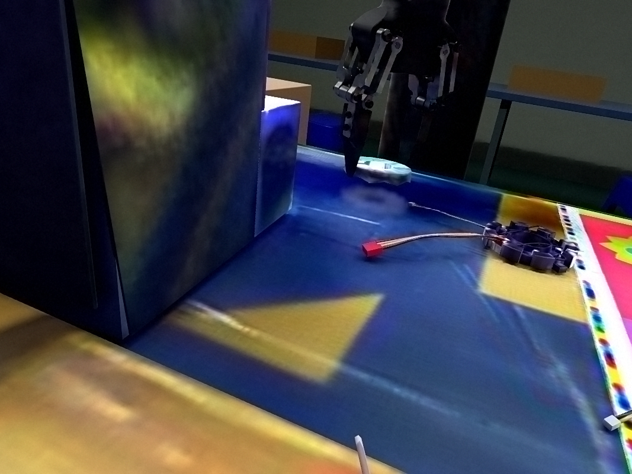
distance from camera to the silvery-white ring near (389, 173): 36 cm.
Euclidean distance the silvery-white ring near (389, 173) to the point at (21, 188): 27 cm.
the point at (116, 181) ↔ the point at (254, 118) distance: 10 cm.
